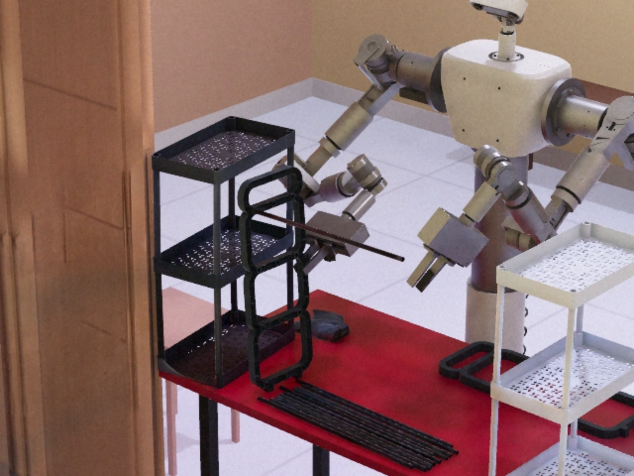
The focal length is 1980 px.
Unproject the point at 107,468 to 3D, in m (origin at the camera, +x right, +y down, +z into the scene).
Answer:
(-0.576, 0.633, 5.441)

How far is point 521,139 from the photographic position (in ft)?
16.377

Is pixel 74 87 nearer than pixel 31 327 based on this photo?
Yes

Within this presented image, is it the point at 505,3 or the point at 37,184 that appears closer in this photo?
the point at 505,3

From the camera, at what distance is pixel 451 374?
5.068 m

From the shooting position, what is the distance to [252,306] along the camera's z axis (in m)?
4.905

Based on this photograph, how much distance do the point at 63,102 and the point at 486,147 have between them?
1209 millimetres

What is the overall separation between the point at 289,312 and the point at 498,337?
2.654 ft

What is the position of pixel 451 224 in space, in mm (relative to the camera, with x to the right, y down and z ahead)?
(299, -30, 4405)

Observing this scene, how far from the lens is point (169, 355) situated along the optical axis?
5160mm

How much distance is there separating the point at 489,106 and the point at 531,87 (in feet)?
0.446

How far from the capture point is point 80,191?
515.6 cm

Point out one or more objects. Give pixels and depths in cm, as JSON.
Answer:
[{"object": "white tray shelf", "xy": [611, 241], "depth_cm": 448.1}, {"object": "black tray shelf", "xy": [209, 277], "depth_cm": 490.9}, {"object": "black bar", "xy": [341, 434], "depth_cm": 478.2}, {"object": "dark bar", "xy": [357, 244], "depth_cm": 458.9}]

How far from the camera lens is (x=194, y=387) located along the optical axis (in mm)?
5051

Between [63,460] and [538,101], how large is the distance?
67.38 inches

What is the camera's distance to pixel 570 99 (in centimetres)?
493.3

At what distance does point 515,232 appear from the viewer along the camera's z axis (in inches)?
185.43

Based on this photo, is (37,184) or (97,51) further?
(37,184)
